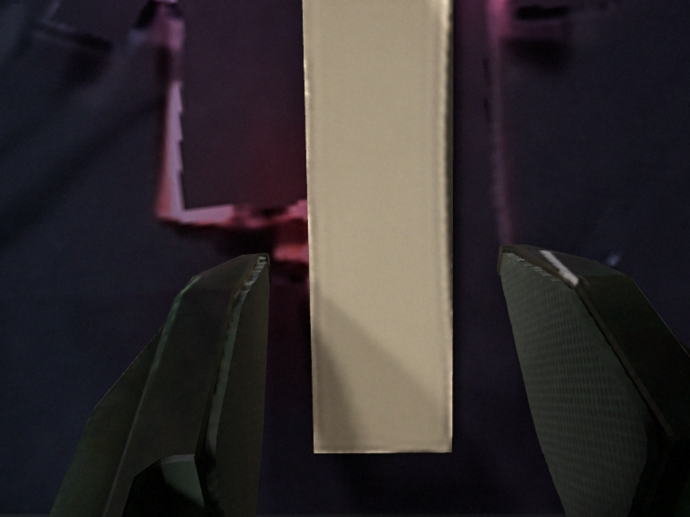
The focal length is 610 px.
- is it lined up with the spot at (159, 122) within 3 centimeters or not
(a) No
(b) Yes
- (a)
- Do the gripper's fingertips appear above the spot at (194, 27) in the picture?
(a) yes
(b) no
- (b)
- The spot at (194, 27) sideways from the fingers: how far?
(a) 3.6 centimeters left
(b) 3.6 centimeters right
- (a)
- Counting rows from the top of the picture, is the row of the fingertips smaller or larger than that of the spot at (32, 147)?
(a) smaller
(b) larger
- (b)
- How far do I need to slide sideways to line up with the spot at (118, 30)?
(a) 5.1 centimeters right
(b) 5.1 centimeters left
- (b)
